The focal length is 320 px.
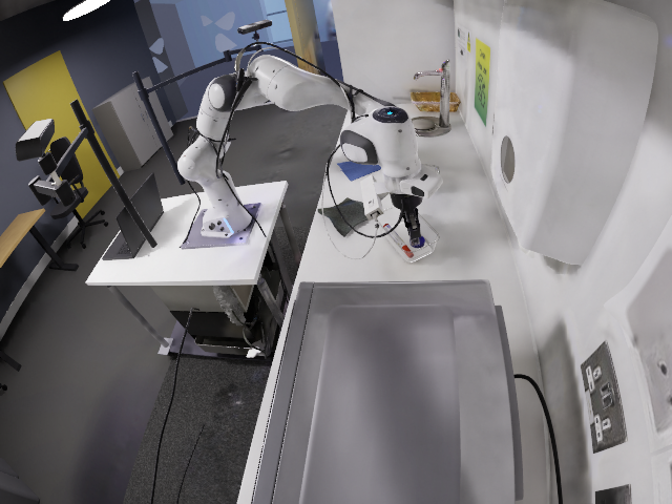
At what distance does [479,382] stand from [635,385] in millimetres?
209

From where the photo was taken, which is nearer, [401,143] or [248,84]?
[401,143]

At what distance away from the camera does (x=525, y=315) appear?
63.8cm

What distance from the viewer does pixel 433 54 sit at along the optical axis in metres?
1.330

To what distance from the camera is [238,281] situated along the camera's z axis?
105.9 centimetres

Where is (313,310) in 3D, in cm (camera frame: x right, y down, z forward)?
(-3.1, 8.1, 44.1)

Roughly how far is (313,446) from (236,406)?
139.3 centimetres

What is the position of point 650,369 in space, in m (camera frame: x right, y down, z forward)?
(0.351, 0.131, 0.218)

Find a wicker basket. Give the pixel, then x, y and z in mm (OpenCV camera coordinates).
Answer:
(425,105), at (434, -709, 1405)

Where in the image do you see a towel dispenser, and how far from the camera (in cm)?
[555,141], 28.6 cm

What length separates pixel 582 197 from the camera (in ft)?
1.062

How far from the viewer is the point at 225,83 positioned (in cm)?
70.0

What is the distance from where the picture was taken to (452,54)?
4.303ft

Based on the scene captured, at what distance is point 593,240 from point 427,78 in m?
1.374

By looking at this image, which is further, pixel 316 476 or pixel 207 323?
pixel 207 323

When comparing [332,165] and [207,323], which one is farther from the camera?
[207,323]

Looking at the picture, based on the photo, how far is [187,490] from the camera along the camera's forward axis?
1158 millimetres

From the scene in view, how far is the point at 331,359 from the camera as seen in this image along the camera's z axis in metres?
0.384

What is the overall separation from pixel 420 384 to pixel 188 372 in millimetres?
1708
